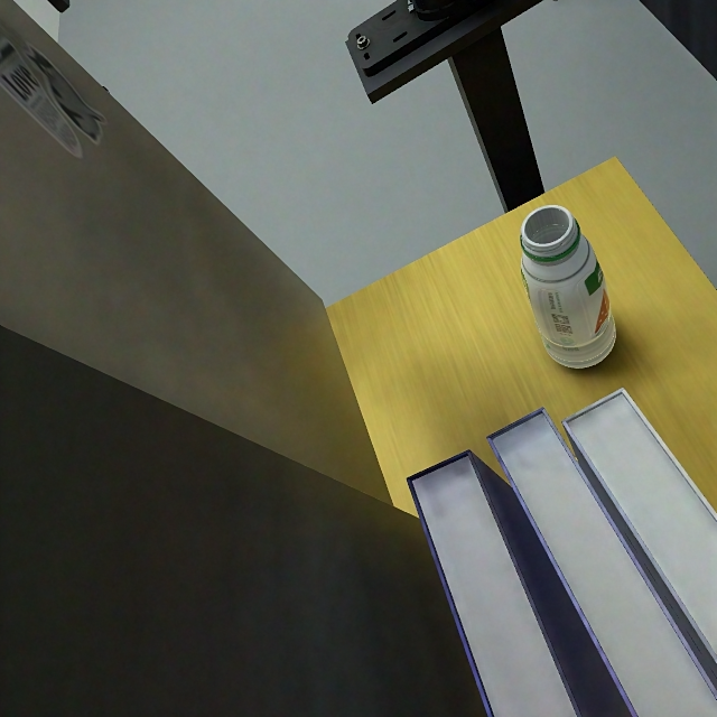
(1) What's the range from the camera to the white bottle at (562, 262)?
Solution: Around 41.0cm.
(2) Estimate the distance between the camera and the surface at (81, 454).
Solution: Around 14.6cm.
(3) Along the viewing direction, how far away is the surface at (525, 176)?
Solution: Around 71.0cm.
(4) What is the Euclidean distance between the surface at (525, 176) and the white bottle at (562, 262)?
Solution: Around 34.4cm.
